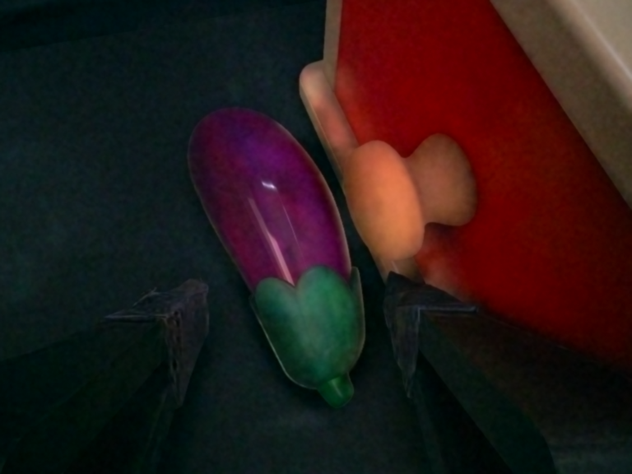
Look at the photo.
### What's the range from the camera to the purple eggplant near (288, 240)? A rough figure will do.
13 centimeters

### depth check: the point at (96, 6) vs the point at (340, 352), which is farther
the point at (96, 6)

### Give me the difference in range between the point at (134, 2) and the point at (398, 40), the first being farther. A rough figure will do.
9 centimeters

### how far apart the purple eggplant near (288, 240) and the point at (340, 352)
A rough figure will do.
3 centimeters

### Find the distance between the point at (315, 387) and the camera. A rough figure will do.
13 centimeters

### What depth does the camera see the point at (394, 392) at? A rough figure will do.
14 centimeters

